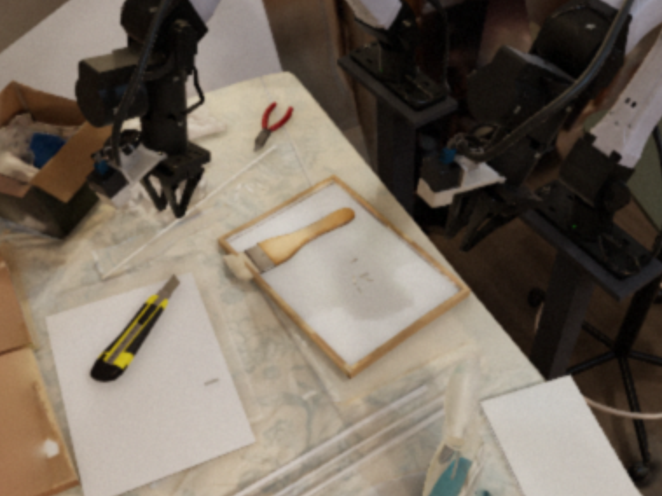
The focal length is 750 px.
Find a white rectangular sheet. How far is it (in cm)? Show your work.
Location: (126, 446)
Edge pixels: (66, 412), (221, 354)
Apparent size = sqrt((221 - 66)**2 + (412 - 354)**2) = 165 px
True size ~ 19.5 cm
Distance = focal length * true size / apparent size = 750 * 19.5 / 165 = 88.6 cm
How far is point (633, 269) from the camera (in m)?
1.05
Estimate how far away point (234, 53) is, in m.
1.80
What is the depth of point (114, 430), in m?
0.90
